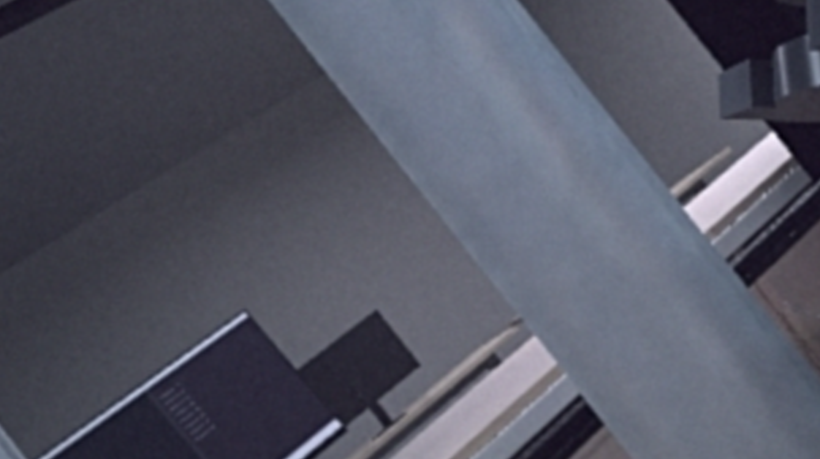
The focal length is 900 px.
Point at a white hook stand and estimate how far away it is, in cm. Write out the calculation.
Location: (495, 88)
Edges: (507, 300), (659, 179)
Apparent span = √((659 − 507)² + (300 − 179)²) = 194 px
Physical span ≈ 1.8 cm
Distance from the camera = focal length × physical span / apparent span = 900 × 1.8 / 194 = 8.4 cm
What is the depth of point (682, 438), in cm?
7.8
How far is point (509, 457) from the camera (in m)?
1.384
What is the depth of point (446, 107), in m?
0.078
